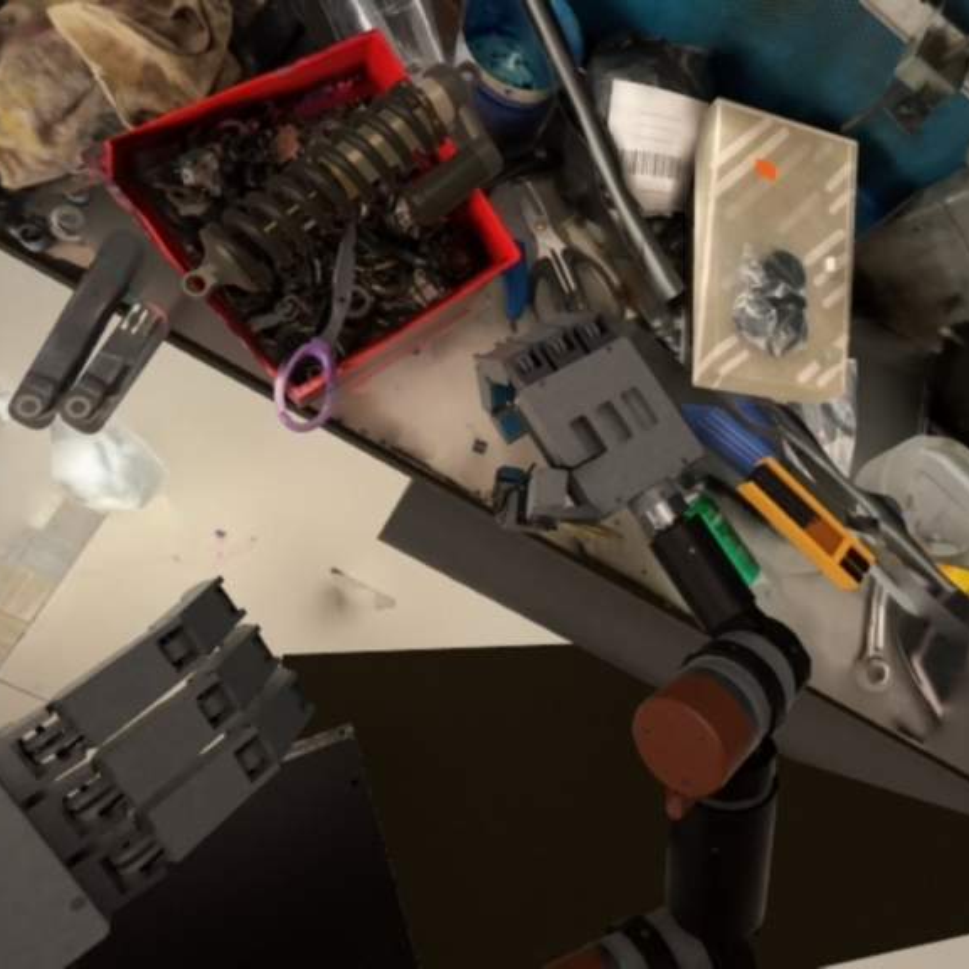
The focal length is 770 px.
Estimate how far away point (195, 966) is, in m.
0.96
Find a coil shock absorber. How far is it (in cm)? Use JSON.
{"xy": [438, 96], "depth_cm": 59.2}
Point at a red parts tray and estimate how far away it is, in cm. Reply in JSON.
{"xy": [281, 88], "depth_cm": 60.1}
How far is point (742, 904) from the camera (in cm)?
55.6
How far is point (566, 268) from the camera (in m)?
0.79
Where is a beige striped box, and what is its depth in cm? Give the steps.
Location: (806, 170)
Edges: (765, 397), (777, 116)
Span in pixels = sqrt((777 - 765)^2 + (397 - 116)^2) = 281 px
Actual span: about 26.6 cm
Distance from the camera = focal length * actual span / span in pixels = 770 * 26.6 / 281 = 72.9 cm
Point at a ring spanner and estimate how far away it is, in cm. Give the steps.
Location: (875, 635)
Edges: (873, 598), (873, 691)
Span in pixels = 691 - 598 = 93 px
Actual span: about 9.8 cm
Distance from the camera = focal length * actual span / span in pixels = 770 * 9.8 / 93 = 81.1 cm
